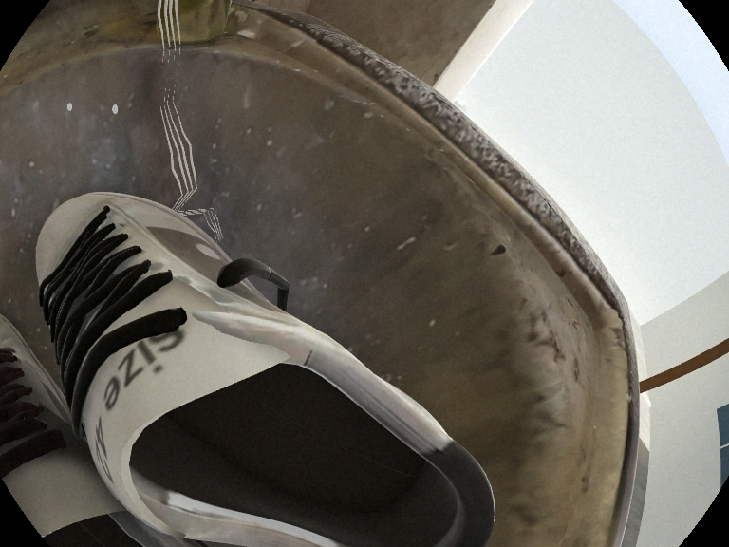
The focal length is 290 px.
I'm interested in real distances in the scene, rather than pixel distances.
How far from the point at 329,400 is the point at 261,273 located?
0.258ft

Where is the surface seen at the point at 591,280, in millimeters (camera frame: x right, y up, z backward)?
(171, -5, -169)

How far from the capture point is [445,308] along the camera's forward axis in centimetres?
17.6

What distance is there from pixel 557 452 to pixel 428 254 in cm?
14.4

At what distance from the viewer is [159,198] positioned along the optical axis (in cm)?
17.6

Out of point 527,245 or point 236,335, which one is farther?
point 527,245

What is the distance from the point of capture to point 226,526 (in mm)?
58

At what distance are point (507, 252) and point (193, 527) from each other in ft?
0.627

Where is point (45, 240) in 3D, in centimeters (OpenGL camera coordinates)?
(-18.8, 1.9, -9.2)

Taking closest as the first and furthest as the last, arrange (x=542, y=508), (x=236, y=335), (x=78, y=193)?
(x=236, y=335)
(x=542, y=508)
(x=78, y=193)

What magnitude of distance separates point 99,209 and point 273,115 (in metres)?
0.127

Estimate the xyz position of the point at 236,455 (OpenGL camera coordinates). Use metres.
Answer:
(-0.065, -0.093, -0.116)

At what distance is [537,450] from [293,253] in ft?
0.665

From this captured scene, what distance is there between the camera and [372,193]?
7.08 inches

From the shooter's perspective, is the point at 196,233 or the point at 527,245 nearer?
the point at 196,233

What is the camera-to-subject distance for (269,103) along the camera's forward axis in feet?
0.542

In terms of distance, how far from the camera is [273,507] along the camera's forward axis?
94 mm

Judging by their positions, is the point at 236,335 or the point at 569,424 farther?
the point at 569,424

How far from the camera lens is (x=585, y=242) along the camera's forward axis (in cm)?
18.0

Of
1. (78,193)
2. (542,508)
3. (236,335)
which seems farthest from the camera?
(78,193)

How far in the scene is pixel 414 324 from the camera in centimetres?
18.4

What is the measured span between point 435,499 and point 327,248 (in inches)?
6.47

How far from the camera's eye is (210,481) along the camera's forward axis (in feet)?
0.277
